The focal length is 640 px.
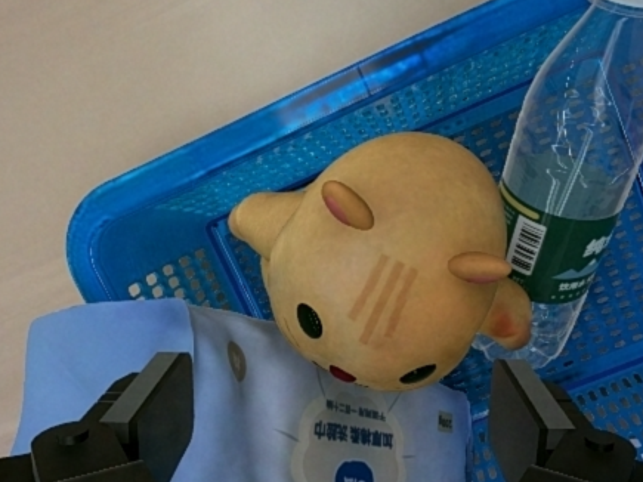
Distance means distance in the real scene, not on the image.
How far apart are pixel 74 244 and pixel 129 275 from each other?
0.106 ft

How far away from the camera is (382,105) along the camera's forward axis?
326 millimetres

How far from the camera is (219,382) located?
223 millimetres

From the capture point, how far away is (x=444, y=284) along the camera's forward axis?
8.46 inches

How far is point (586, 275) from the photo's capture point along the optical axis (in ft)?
1.06

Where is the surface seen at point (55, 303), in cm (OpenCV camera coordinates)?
(-18.1, 4.4, 45.4)

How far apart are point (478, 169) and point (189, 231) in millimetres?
225

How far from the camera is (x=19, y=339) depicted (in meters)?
0.46

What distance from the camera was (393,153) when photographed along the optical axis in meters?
0.23

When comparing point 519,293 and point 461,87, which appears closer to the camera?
point 519,293

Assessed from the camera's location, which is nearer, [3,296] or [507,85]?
[507,85]

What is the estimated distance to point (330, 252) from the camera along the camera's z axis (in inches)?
8.62

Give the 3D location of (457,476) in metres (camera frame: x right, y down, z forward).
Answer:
(0.074, 0.129, 0.338)

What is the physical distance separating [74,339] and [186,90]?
0.664 feet

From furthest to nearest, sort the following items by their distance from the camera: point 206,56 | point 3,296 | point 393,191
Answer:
point 3,296 → point 206,56 → point 393,191

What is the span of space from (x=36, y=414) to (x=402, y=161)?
0.616 feet

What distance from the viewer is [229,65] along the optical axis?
16.14 inches
